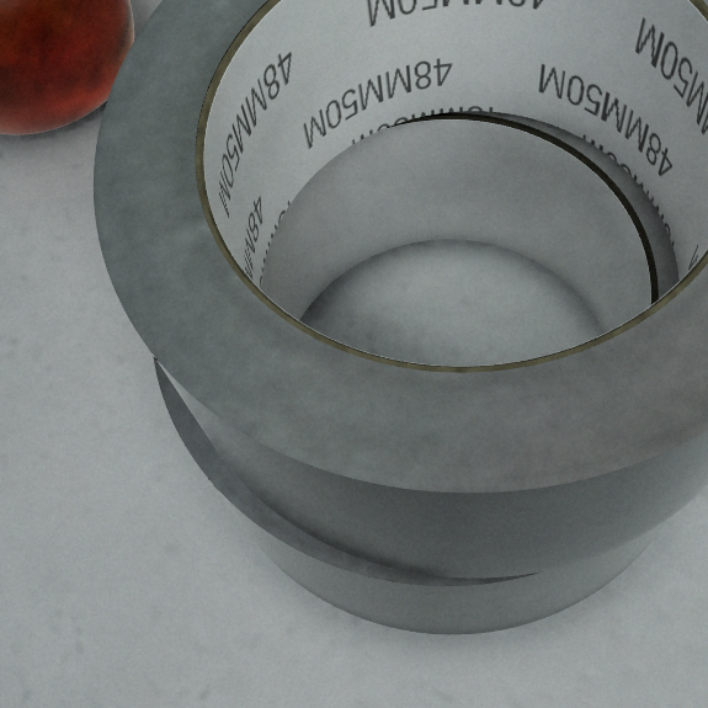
**The spot at pixel (x=527, y=468) is how far from the camera? [cm] Format: JSON**
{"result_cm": 13.1}

**The spot at pixel (x=640, y=317) or the spot at pixel (x=639, y=185): which one is farther away from the camera? Format: JSON**
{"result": "spot at pixel (x=639, y=185)"}

**Is the spot at pixel (x=466, y=420) less than 30 centimetres away from where the picture was taken? Format: JSON**
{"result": true}

**Which one is closer to the lens, the spot at pixel (x=89, y=65) or the spot at pixel (x=260, y=83), in this image? Format: JSON**
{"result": "spot at pixel (x=260, y=83)"}

**Kindly provide the distance between the spot at pixel (x=639, y=185) and the spot at pixel (x=89, y=65). [cm] Format: JSON**
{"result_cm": 14.5}

